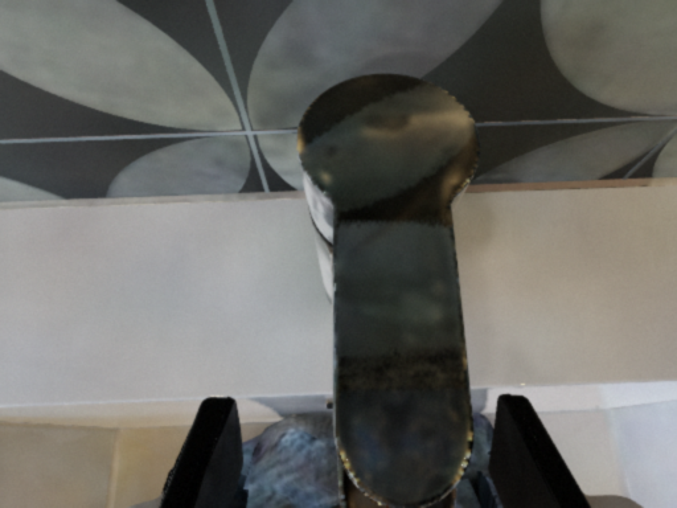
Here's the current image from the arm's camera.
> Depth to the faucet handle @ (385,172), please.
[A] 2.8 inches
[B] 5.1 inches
[B]
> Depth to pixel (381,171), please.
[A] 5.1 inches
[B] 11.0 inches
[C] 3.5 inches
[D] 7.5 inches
[A]
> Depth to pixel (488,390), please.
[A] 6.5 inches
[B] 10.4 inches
[B]
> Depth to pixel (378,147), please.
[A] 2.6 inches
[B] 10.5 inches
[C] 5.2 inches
[C]
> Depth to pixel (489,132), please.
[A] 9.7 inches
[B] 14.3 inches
[A]
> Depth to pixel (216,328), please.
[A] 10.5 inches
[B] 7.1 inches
[A]
